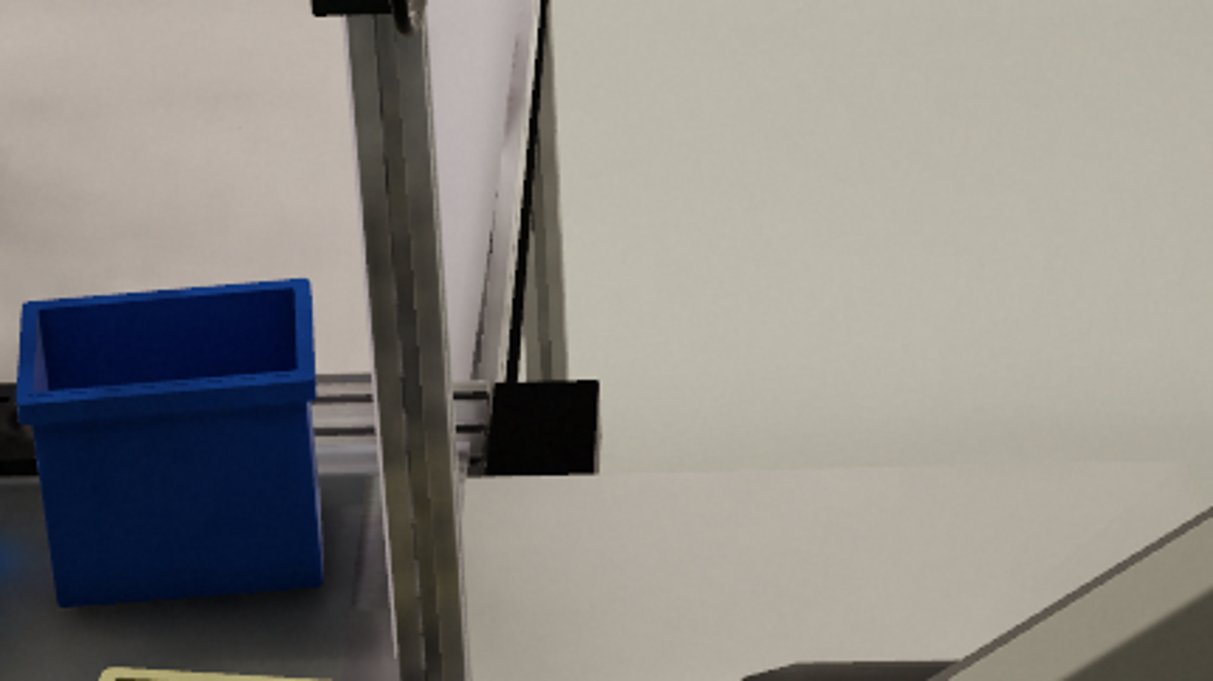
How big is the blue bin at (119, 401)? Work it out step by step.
True size ≈ 14.9 cm
Edges: (159, 290), (184, 598)
Size in pixels = √((184 − 159)² + (598 − 290)²) = 309 px
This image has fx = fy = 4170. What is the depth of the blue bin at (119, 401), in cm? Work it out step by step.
Distance from the camera = focal length × true size ÷ size in pixels = 4170 × 14.9 ÷ 309 = 201.1 cm
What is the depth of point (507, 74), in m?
2.469
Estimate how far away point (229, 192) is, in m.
2.321
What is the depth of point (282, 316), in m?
2.009
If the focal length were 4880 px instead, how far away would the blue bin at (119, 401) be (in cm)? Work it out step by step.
Distance from the camera = focal length × true size ÷ size in pixels = 4880 × 14.9 ÷ 309 = 235.3 cm
